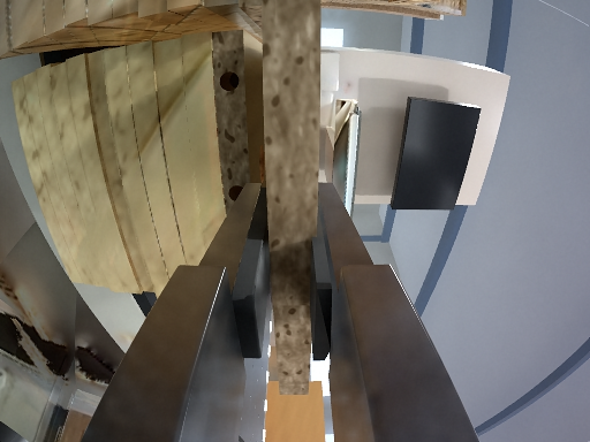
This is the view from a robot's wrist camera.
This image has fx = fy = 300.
range to the wood board at pixel x=288, y=114 (centimeters)	4.2
3D dist the surface at x=62, y=60 to the wood board at pixel x=288, y=114 (centimeters)	12.9
distance the surface at x=211, y=96 to the surface at x=239, y=61 (centimeters)	1.2
closest to lens, the surface at x=69, y=104 or the surface at x=455, y=155	surface at x=69, y=104
camera depth of the surface at x=211, y=96 (centimeters)	7.3
the surface at x=62, y=60/the surface at x=244, y=192 farther from lens	surface at x=62, y=60
the surface at x=449, y=115 camera distance (centimeters)	101.8
the surface at x=244, y=192 → the surface at x=455, y=155 length (centimeters)	128.1
